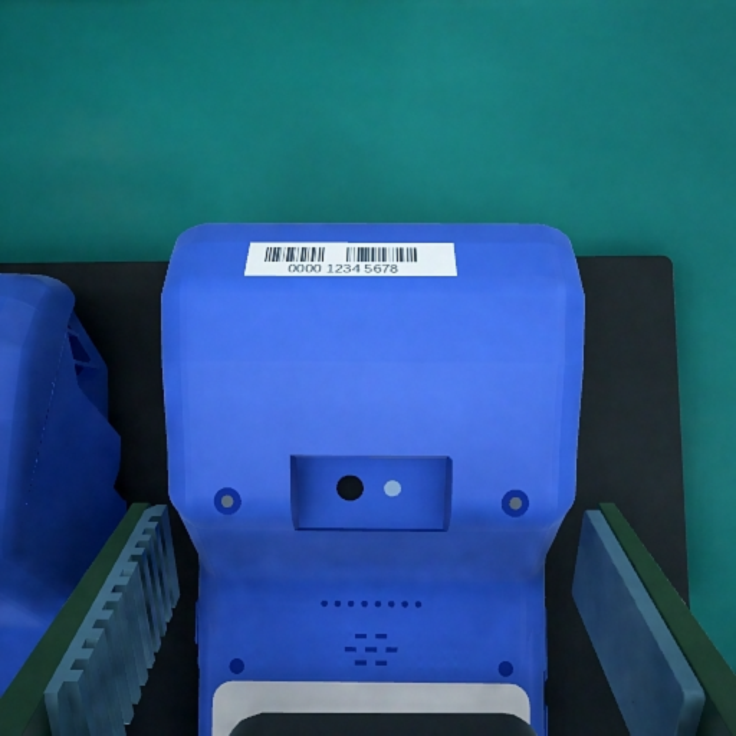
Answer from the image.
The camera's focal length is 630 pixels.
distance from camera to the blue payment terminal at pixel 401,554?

about 125 mm

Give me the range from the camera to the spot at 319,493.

about 115 mm

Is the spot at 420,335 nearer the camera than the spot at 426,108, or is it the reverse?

the spot at 420,335

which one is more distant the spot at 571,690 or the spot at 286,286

the spot at 571,690

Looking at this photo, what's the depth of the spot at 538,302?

about 112 mm

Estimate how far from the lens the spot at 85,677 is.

about 96 mm

